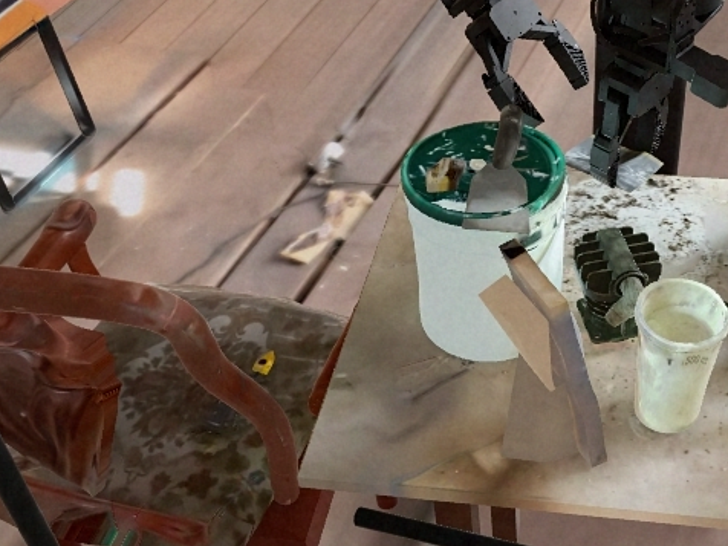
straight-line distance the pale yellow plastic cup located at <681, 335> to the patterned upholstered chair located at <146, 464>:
0.87 m
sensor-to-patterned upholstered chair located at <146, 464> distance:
1.61 m
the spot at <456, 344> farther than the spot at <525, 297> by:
0.26 m
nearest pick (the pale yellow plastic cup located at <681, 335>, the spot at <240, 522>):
the pale yellow plastic cup located at <681, 335>
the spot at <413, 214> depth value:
1.18 m
